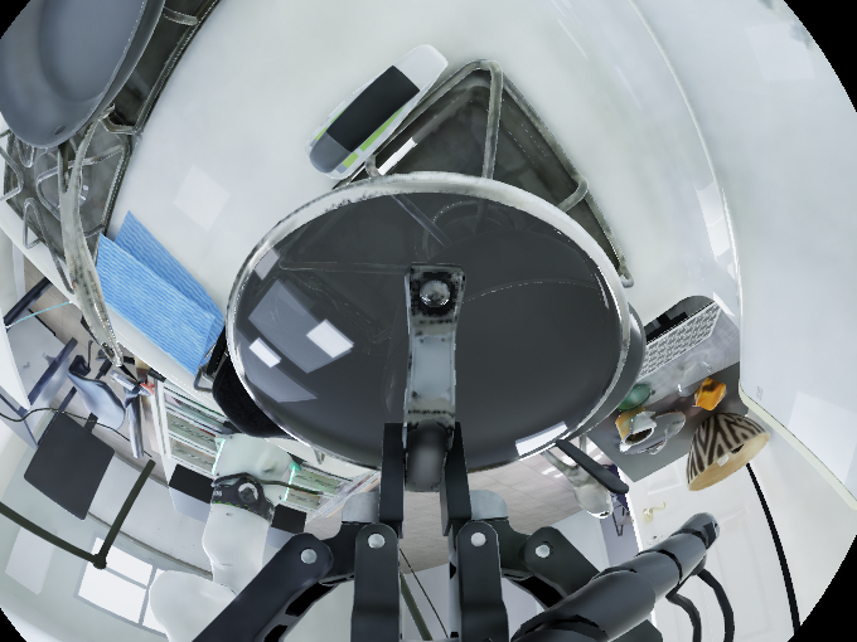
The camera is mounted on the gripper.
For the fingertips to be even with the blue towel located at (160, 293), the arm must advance 6.9 inches.
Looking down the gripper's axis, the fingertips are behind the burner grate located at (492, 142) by 5.4 inches.
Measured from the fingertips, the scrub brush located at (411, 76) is 6.4 inches away.
